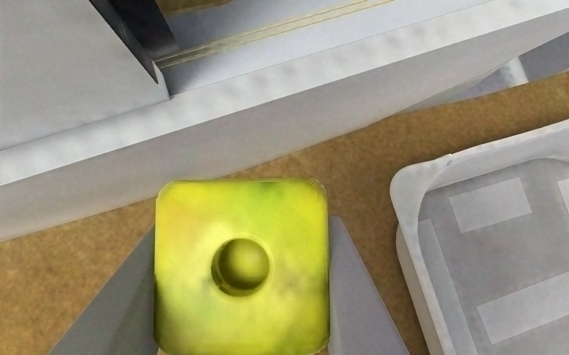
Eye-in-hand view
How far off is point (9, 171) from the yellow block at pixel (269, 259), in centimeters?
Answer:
18 cm
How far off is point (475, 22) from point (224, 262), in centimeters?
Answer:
20 cm
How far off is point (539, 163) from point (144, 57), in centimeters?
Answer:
46 cm
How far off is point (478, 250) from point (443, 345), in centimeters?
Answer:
15 cm
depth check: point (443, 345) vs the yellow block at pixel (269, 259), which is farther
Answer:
point (443, 345)
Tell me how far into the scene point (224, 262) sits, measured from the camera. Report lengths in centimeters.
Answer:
8 cm
